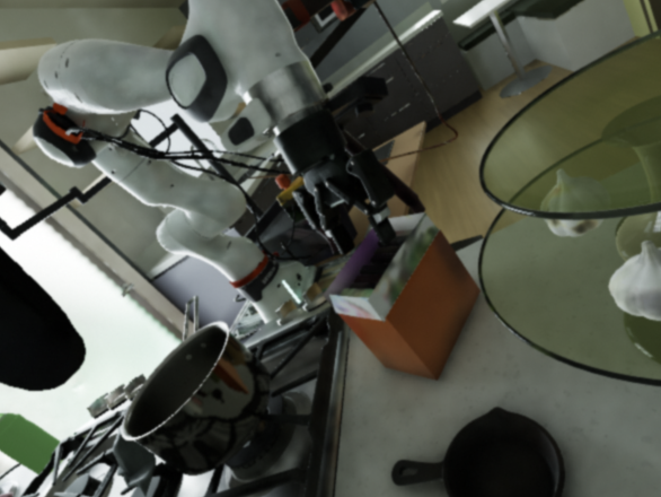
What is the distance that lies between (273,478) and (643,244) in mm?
403

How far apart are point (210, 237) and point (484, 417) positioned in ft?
2.546

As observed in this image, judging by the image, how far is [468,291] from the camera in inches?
19.23

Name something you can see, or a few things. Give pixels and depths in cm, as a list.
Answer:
- orange box (425, 323): 43.8 cm
- steel pot (185, 430): 45.1 cm

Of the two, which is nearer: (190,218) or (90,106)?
(90,106)

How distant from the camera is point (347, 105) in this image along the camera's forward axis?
46.6cm

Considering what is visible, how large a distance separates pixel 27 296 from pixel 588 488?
0.396 meters

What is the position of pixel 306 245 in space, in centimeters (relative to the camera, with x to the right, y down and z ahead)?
(-7.0, -1.6, 115.4)

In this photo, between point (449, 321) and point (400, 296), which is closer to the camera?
point (400, 296)

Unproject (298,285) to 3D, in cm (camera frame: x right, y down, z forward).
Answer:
(-8.6, 9.2, 106.9)

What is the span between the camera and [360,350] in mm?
569

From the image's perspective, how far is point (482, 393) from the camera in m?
0.399

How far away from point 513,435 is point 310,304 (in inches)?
15.91

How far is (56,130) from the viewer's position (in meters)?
0.646

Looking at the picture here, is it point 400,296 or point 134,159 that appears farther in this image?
point 134,159

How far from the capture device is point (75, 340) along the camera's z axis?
0.819 ft

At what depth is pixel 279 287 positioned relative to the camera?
1028mm

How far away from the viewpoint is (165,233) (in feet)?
3.138
